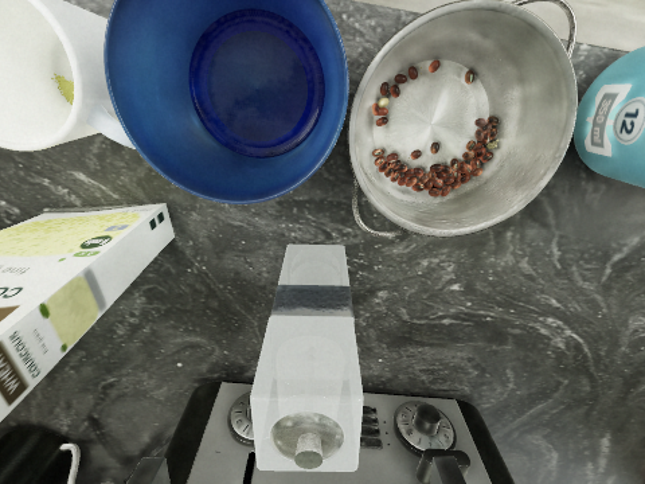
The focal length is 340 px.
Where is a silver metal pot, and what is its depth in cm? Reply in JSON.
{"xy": [534, 121], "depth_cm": 20.9}
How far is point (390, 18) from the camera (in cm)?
21.1
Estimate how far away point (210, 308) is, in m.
0.30
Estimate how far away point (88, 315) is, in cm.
17.4
